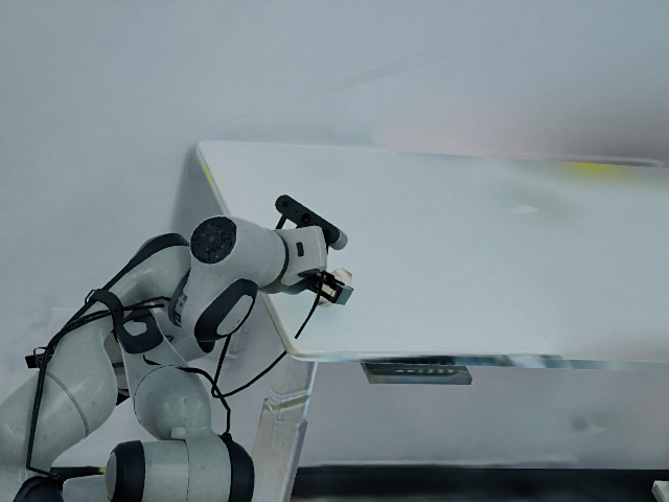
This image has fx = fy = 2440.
### What is the depth value of point <166, 420>? Answer in m. No need to be exact.
3.5 m

### What's the z-distance of point <176, 316> from the camera? Answer in m. No need to be exact.
3.4 m

### Depth of point <341, 295> from the viewer? Answer in m. No need to be exact.
3.5 m

### What's the distance from my viewpoint to point <211, 297>? Answer in m. No need to be exact.
3.4 m

### Report the depth value at point <245, 458>. Answer in m. No need to be exact.
3.5 m

### Kindly provide the distance between point <166, 420> and point <341, 295>. Answer in m. No need to be exact.
0.3 m

### I want to know how far point <245, 458> is from point <62, 386>. Answer in m. No need to be exact.
0.4 m

